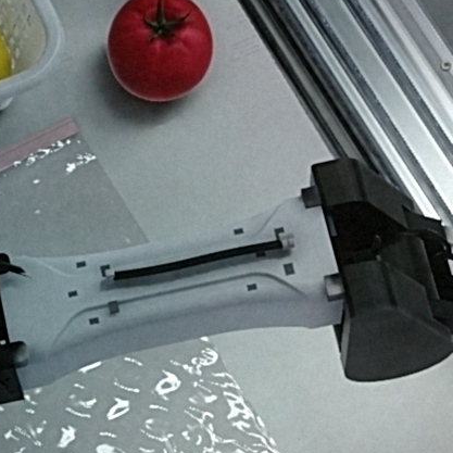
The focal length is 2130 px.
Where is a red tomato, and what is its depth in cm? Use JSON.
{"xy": [156, 55], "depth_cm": 155.6}
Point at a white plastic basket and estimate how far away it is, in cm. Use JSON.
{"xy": [46, 34], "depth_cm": 151.1}
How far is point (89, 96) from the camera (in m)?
1.609
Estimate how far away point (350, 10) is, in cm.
162.7
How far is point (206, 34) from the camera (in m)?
1.572
